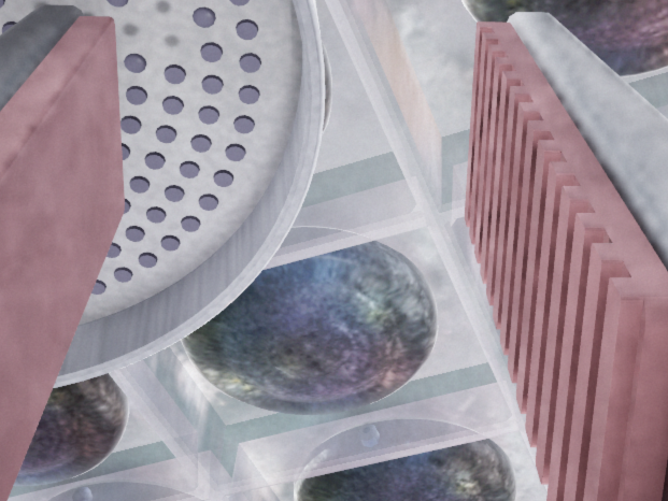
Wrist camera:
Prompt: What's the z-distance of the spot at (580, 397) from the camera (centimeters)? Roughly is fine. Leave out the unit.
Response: 6

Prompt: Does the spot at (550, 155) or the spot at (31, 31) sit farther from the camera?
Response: spot at (31, 31)

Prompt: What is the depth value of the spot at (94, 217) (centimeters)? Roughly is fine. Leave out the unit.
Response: 10

